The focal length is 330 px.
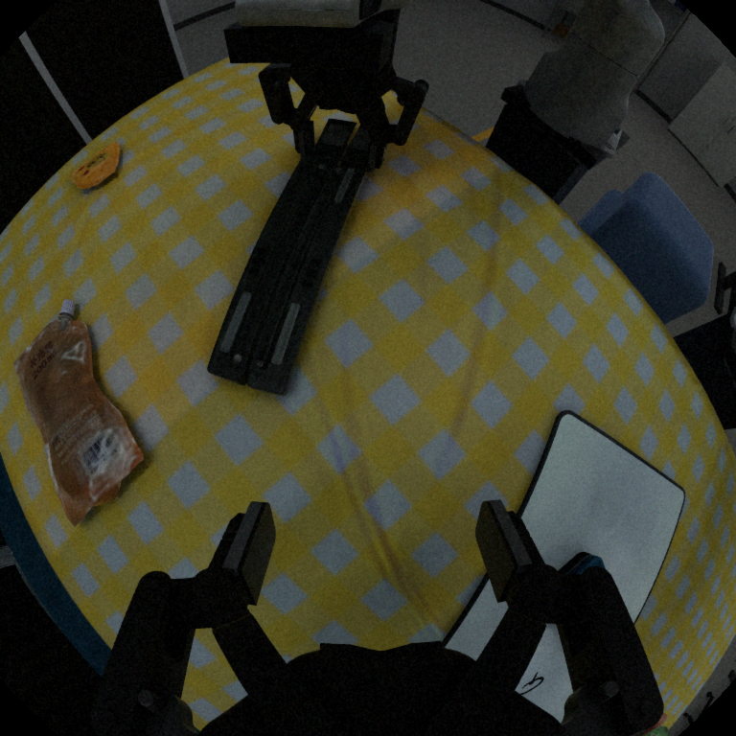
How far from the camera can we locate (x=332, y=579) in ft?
0.670

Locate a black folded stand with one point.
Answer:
(280, 255)

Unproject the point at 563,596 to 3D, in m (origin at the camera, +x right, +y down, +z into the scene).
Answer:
(0.060, 0.071, 0.073)

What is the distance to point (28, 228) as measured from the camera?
0.251m

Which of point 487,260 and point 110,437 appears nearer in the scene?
point 110,437

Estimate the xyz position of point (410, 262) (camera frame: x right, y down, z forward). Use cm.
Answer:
(3.5, -8.8, 26.5)

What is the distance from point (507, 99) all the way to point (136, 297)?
0.540 metres

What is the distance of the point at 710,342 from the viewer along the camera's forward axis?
33.9cm

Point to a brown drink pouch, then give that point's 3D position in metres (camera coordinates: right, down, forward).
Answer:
(91, 456), at (-0.207, 0.066, 0.181)

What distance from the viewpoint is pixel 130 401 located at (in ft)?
0.724

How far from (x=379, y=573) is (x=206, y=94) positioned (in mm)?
592

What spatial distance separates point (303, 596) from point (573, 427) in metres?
0.252

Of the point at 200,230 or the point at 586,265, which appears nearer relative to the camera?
the point at 200,230

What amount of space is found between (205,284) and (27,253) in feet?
1.012

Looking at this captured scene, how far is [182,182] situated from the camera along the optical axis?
272mm

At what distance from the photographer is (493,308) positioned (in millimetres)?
260

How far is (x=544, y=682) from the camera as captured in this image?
180 mm

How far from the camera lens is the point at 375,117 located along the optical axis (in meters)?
0.215

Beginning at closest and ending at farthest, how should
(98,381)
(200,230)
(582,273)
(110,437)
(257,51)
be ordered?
(257,51) → (110,437) → (98,381) → (200,230) → (582,273)
